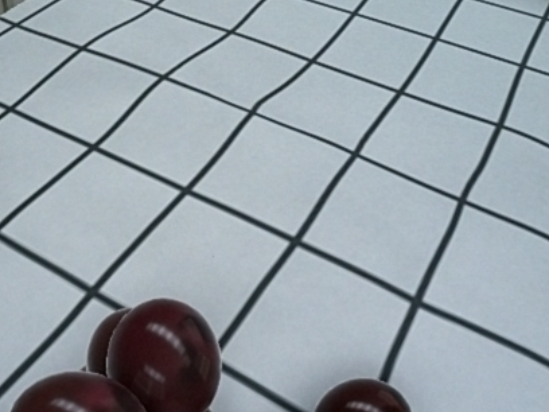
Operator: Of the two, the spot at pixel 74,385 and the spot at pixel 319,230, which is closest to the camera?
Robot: The spot at pixel 74,385.
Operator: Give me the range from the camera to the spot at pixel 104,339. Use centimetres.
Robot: 11 cm.
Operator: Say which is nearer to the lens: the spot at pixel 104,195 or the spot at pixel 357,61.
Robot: The spot at pixel 104,195.
